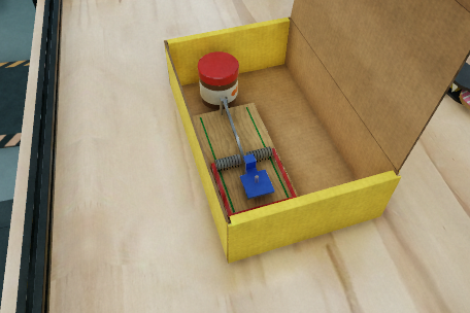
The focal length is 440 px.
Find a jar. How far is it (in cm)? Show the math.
Position in the image: (216, 78)
Opposite edges: (199, 80), (238, 80)
Apparent size = 238 - 199 = 39 px
Physical size: about 4.3 cm
Depth = focal length * physical size / apparent size = 440 * 4.3 / 39 = 48.5 cm
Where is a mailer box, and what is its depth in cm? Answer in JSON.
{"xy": [354, 107], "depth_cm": 41.8}
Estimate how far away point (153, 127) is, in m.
0.495
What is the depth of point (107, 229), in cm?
40.9
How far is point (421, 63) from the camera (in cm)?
32.2
